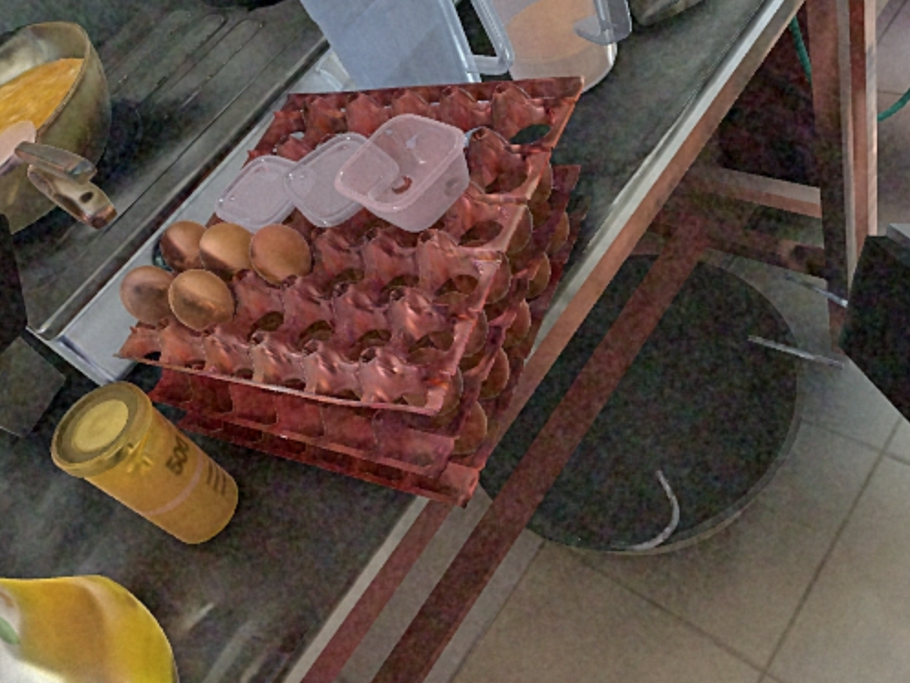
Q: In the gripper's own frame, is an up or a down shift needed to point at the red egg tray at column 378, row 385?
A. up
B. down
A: B.
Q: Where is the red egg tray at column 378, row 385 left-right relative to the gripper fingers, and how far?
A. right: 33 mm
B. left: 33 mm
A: B.
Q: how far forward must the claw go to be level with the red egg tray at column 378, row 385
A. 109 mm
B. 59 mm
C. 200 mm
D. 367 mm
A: D.
